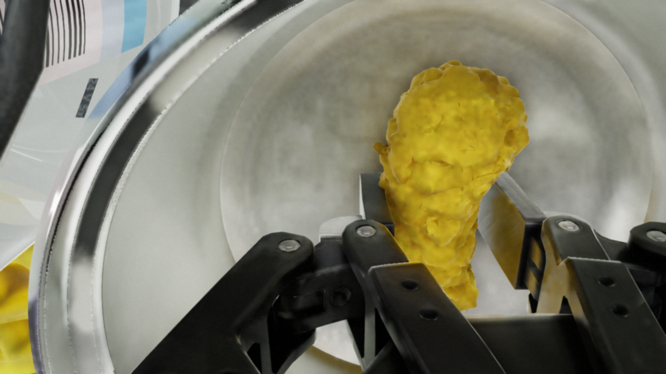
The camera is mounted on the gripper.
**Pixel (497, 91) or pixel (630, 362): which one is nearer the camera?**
pixel (630, 362)

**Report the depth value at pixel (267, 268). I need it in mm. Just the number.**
114

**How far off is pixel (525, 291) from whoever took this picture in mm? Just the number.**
207

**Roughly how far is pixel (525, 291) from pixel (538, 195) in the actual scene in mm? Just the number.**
41

